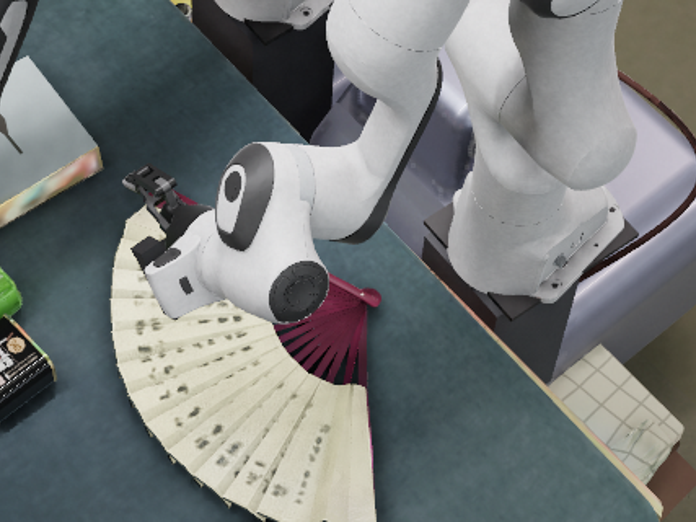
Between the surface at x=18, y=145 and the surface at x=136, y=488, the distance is 1.5 feet.
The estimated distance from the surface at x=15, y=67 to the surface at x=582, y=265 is 2.4 feet.
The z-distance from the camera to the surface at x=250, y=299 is 6.7 feet.
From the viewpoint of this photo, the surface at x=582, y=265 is 8.1 feet away.
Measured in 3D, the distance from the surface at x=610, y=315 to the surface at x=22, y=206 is 2.9 feet.
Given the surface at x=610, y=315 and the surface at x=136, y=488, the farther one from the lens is the surface at x=610, y=315.
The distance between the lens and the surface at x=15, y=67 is 8.3 feet.
